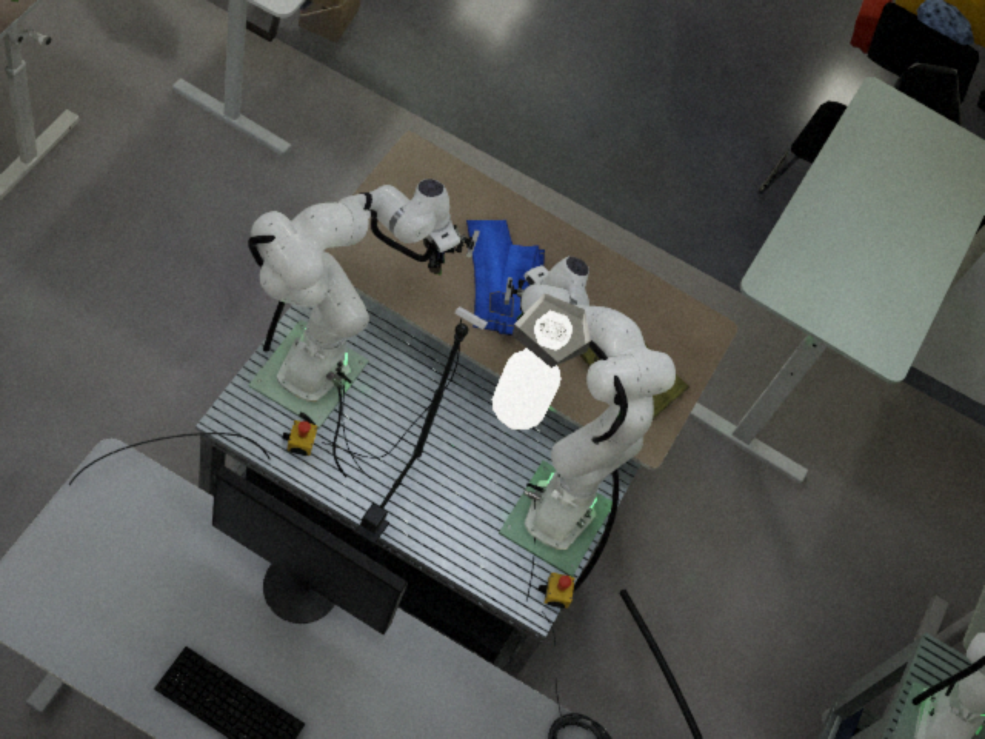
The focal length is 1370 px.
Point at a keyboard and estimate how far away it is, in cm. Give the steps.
Location: (203, 679)
Edges: (214, 729), (244, 683)
Span in the image = √((244 − 214)² + (729 − 683)²) = 55 px
True span ≈ 13.1 cm
Distance from the camera = focal length × true span / span in the image = 1370 × 13.1 / 55 = 326.3 cm
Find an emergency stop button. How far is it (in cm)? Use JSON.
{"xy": [302, 431], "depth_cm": 373.7}
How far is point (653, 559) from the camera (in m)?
4.702
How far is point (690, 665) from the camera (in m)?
4.536
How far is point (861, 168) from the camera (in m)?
4.588
